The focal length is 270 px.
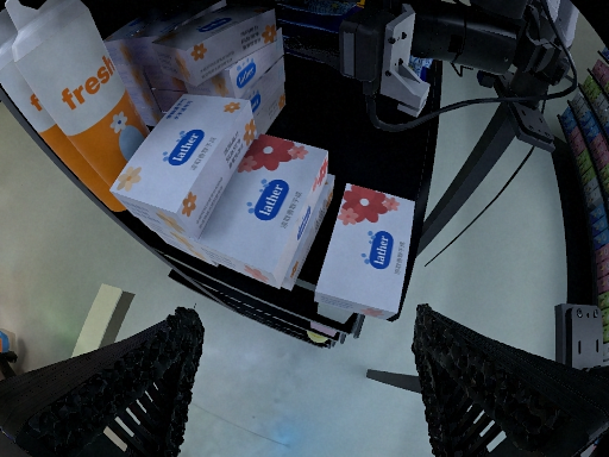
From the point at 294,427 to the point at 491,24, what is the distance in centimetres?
142.0

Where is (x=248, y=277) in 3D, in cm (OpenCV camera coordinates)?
(-9.5, 8.3, 45.1)

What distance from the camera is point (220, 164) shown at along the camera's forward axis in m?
0.165

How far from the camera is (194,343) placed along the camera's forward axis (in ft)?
0.295

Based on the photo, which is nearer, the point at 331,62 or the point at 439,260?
the point at 331,62

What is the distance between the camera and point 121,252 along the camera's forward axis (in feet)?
4.741

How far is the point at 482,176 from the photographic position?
20.19 inches

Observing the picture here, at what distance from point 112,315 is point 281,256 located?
5.361 ft

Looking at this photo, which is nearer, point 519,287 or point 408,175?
point 408,175

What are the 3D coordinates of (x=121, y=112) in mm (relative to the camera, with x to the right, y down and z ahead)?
(-125, -79, 147)

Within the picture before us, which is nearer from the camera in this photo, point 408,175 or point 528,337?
point 408,175

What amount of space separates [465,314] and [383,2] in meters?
1.501

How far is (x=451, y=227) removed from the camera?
1482 mm

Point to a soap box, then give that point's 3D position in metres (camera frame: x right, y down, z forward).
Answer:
(251,206), at (-0.034, -0.014, 0.174)

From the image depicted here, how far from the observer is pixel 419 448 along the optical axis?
949 millimetres

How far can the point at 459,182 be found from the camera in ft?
1.859

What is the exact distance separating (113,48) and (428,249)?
155.3 cm

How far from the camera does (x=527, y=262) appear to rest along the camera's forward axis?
1358 millimetres
